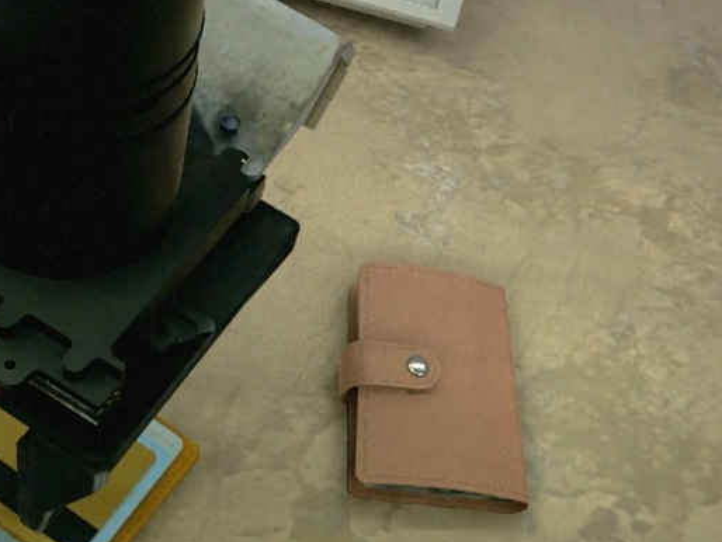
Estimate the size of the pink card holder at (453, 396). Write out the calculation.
Physical span ≈ 10.9 cm
Opposite edges: (434, 268), (434, 506)
Span in the image = 506 − 268 = 238 px
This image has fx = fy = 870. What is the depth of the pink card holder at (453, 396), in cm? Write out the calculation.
Distance from the camera = focal length × physical span / span in the image = 870 × 10.9 / 238 = 39.8 cm
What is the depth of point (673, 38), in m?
0.603
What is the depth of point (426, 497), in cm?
37.1
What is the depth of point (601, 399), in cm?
42.3
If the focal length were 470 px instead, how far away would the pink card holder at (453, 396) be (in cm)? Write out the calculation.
Distance from the camera = focal length × physical span / span in the image = 470 × 10.9 / 238 = 21.5 cm
